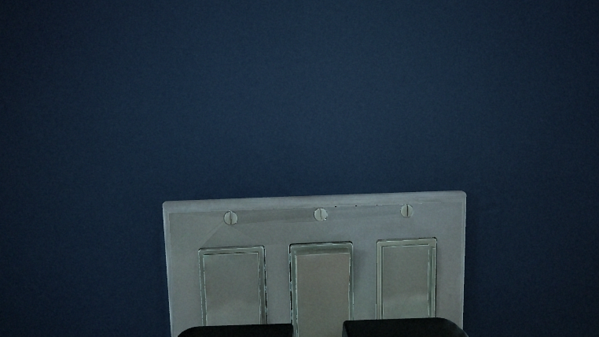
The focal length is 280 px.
Estimate the distance between the camera and the surface at x=461, y=213. I need it in meters. Digits only.
0.152
From this vantage point, how far off is the wall light switch located at x=433, y=216? I need it in meters. Digits only.
0.151
Please tell me the depth of the switch paddle located at x=222, y=279 as seen from the camera. I need it in meters. Digits only.
0.143
Give me the depth of the surface at x=295, y=300. I need it in meters. Digits only.
0.148
From the camera, how far is the surface at x=464, y=194? I need it in meters. Digits only.
0.153
